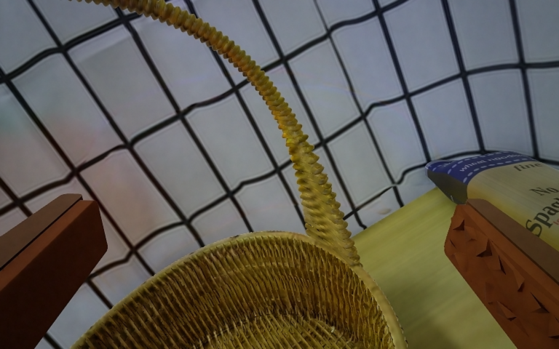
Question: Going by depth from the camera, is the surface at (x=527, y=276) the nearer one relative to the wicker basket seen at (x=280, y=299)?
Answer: yes

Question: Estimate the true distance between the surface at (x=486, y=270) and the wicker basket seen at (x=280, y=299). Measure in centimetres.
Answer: 24.6 centimetres

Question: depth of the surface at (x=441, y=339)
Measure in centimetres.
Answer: 22.3 centimetres

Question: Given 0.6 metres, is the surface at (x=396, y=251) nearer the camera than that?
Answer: yes

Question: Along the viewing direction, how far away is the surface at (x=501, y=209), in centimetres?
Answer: 25.2 centimetres

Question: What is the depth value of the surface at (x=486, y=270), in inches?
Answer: 2.3 inches

